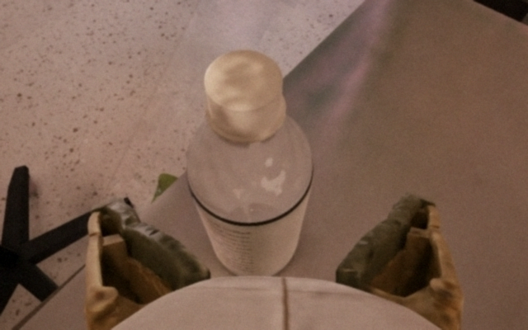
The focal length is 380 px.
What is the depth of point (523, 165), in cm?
34.5
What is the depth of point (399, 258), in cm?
13.8
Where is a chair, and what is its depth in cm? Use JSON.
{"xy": [21, 267], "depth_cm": 99.5}
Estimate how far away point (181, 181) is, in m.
0.339
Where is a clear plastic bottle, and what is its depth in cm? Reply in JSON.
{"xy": [237, 110], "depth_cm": 13.1}
